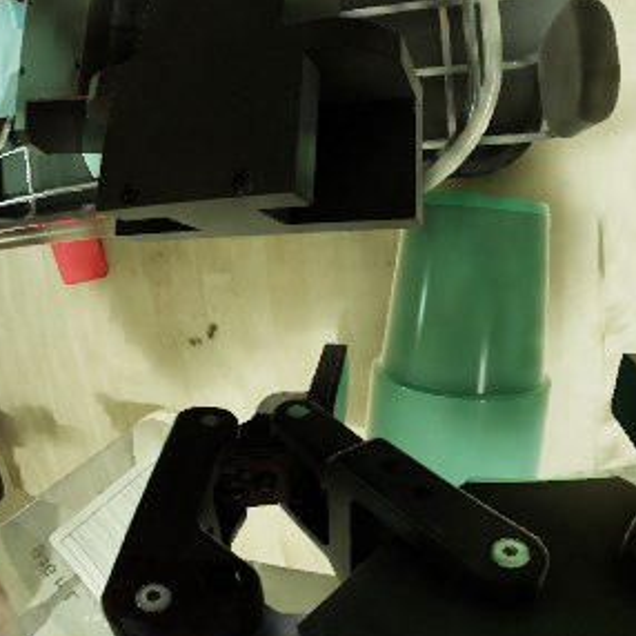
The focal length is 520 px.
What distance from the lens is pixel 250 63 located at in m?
0.115

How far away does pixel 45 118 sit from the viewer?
7.47 inches

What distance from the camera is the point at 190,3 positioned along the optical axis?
0.407 ft

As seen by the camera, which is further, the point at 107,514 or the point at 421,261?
the point at 107,514

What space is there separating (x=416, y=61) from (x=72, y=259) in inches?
10.66

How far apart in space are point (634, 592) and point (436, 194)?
16.6 centimetres

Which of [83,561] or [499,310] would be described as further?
[83,561]

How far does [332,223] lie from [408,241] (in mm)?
81

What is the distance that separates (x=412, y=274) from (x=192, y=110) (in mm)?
118

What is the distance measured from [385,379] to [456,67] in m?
0.132

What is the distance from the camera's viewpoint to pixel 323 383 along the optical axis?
0.423 ft

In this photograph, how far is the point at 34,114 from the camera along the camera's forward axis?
0.184 metres

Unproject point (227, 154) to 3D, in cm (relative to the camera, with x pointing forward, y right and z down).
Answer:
(11.6, -2.1, -3.7)

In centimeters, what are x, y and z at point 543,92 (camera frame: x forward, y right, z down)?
(15.1, 7.4, -7.5)

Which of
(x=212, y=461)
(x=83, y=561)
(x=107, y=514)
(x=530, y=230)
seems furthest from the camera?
(x=107, y=514)

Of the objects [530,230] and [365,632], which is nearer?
[365,632]

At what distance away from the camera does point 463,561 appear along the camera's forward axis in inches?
2.61

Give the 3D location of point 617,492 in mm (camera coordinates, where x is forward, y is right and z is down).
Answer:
(83, 55, 34)

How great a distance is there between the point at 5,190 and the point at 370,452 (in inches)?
14.04

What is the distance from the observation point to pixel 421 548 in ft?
0.242

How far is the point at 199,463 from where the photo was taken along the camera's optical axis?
94 millimetres

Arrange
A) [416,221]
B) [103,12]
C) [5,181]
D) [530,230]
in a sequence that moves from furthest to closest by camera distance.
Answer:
1. [5,181]
2. [530,230]
3. [103,12]
4. [416,221]

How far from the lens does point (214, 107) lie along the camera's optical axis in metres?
0.118
